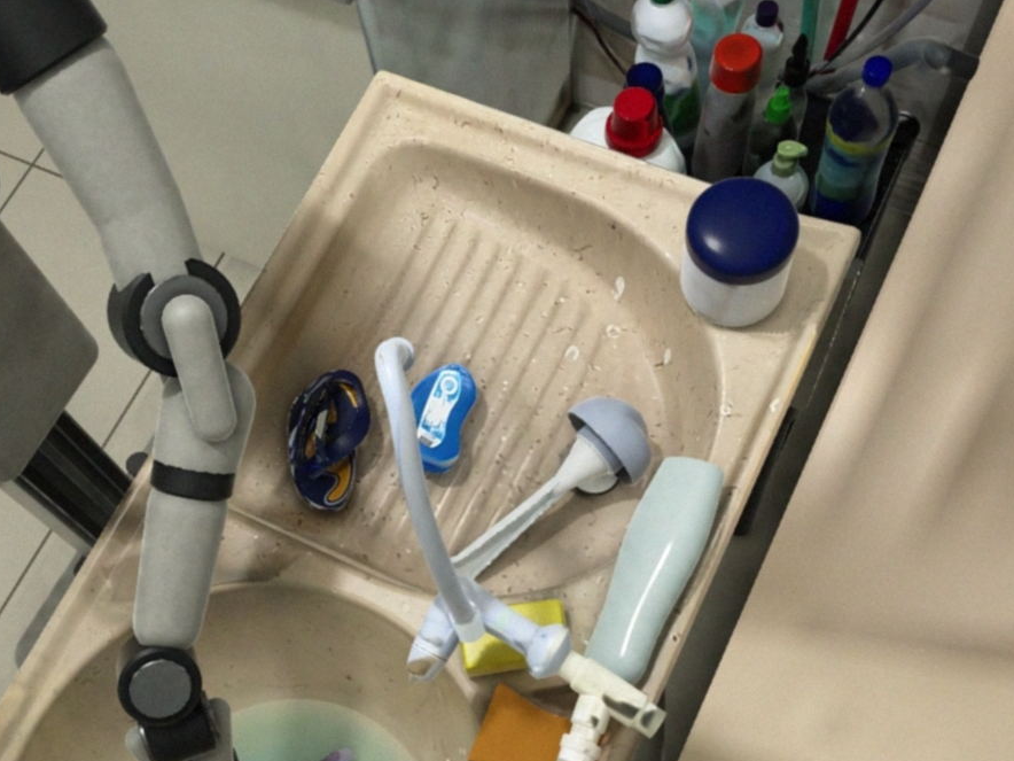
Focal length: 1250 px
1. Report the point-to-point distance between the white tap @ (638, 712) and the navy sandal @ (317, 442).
The estimated distance from the navy sandal @ (317, 442) to the white tap @ (638, 712) is 42.0 centimetres.
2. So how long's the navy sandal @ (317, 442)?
A ruler laid along the navy sandal @ (317, 442) would read about 13.4 centimetres.
